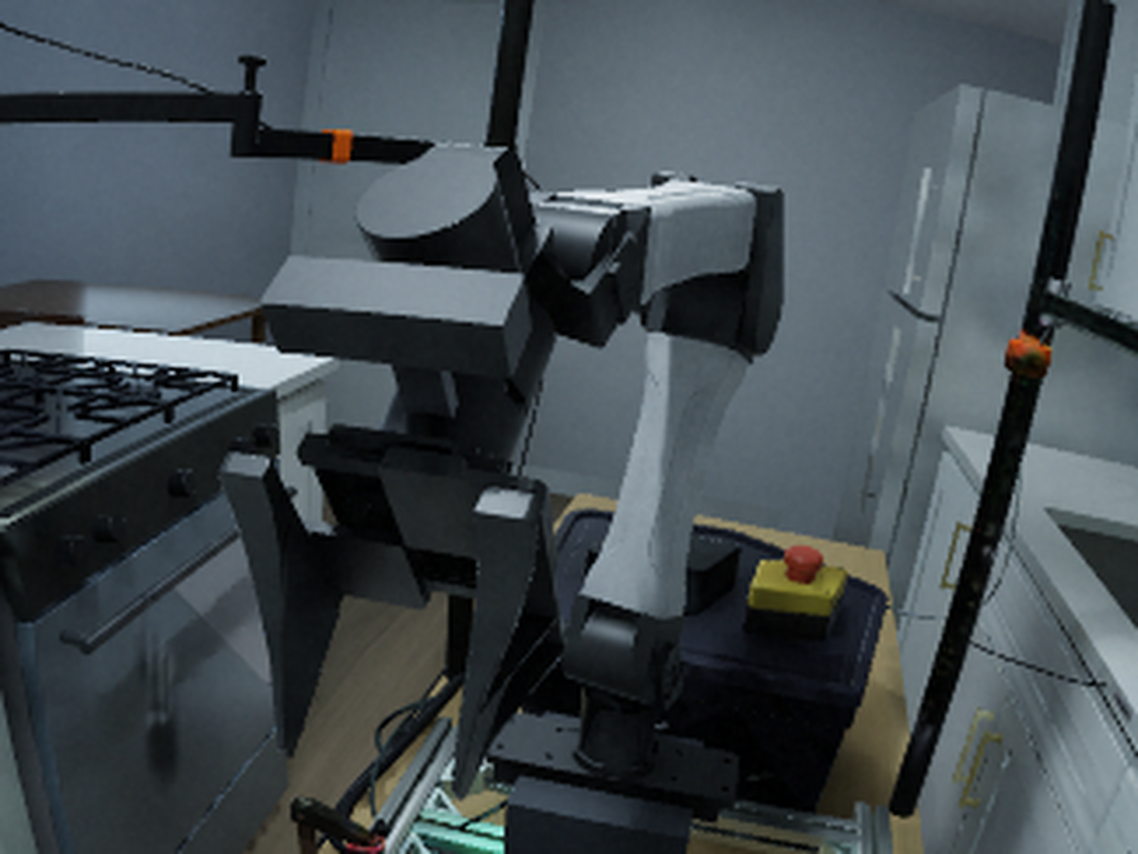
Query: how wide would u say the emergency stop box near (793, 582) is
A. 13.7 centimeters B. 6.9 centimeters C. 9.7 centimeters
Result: C
